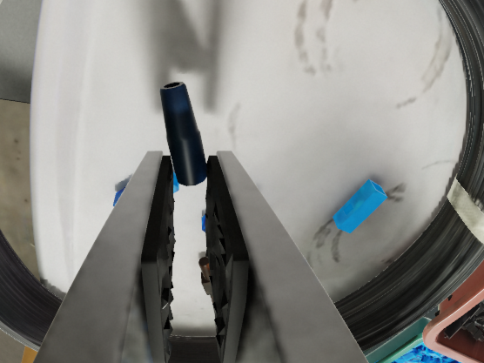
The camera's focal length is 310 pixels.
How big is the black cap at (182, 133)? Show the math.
Real size ≈ 2.5 cm
Edge pixels: (170, 82), (195, 185)
Size in the image = √((195 - 170)² + (185 - 82)²) = 106 px
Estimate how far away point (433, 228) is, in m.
0.141
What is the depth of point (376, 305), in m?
0.169
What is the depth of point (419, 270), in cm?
14.7
